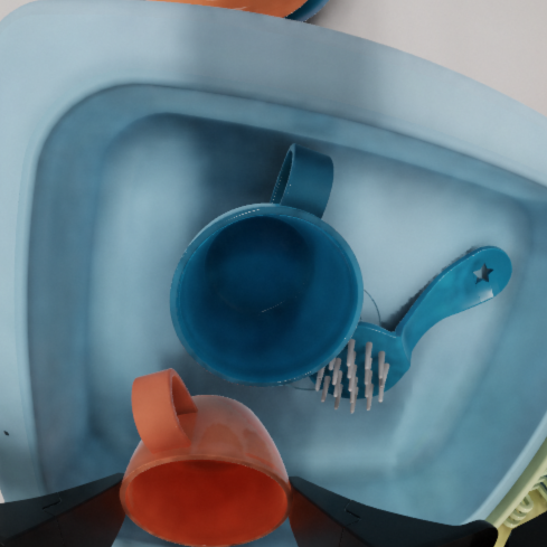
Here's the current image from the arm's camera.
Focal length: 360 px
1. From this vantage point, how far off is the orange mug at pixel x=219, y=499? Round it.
13cm
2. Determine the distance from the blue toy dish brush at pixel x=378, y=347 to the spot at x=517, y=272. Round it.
9cm
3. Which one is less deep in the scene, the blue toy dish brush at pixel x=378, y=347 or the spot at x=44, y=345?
the spot at x=44, y=345
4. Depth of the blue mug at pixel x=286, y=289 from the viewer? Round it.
15cm
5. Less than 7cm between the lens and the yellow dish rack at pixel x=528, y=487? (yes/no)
no
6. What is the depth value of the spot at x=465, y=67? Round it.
17cm
